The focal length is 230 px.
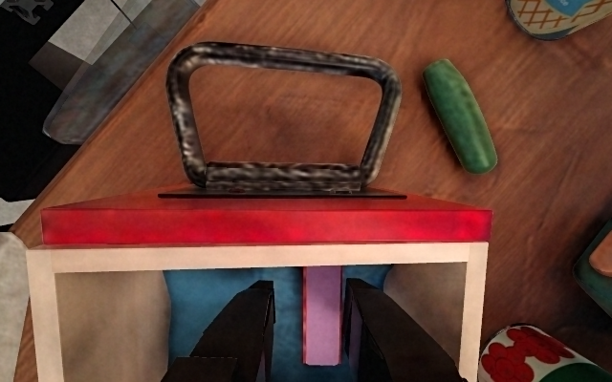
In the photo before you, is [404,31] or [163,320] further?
[404,31]

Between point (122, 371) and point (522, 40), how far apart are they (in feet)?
0.861

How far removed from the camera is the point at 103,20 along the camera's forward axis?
27.69 inches

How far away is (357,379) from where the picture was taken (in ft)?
0.218

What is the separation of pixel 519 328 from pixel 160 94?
0.279 meters

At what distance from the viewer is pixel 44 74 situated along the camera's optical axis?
30.3 centimetres

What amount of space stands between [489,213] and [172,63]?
12.3cm

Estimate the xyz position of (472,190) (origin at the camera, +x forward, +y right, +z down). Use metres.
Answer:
(0.156, 0.112, 0.000)

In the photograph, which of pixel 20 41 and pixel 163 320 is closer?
pixel 163 320

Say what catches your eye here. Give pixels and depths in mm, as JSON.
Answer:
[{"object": "drawer", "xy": [78, 338], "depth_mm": 59}, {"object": "green cucumber", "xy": [448, 106], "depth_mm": 131}]

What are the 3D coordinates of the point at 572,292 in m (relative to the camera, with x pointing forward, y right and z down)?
(0.172, 0.198, 0.076)

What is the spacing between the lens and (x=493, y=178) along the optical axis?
0.156 metres

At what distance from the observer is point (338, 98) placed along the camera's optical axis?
0.140 m

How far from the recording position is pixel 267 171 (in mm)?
93

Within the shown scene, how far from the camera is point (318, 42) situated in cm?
13.6

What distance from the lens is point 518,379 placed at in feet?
0.466

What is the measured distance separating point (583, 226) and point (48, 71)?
0.608 meters

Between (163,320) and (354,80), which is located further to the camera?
(354,80)
